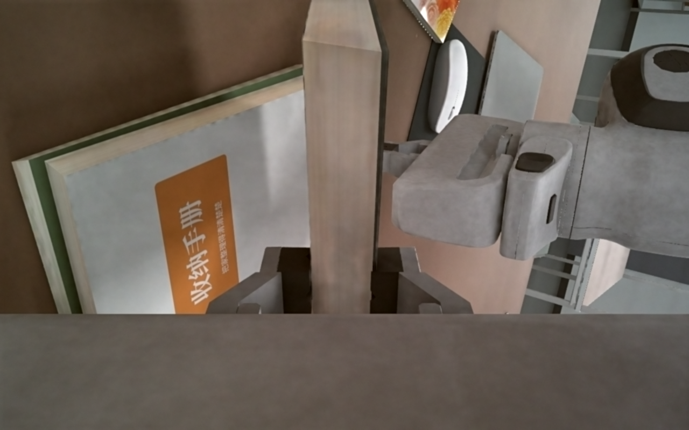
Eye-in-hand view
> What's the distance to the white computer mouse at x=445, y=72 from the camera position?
677 millimetres
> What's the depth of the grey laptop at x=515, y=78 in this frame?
932 millimetres
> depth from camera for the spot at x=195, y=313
392 millimetres
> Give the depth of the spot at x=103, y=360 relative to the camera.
120 millimetres
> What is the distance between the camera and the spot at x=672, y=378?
116 millimetres
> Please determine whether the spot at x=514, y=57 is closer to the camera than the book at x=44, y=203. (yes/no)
no
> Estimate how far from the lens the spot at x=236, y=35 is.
404 millimetres
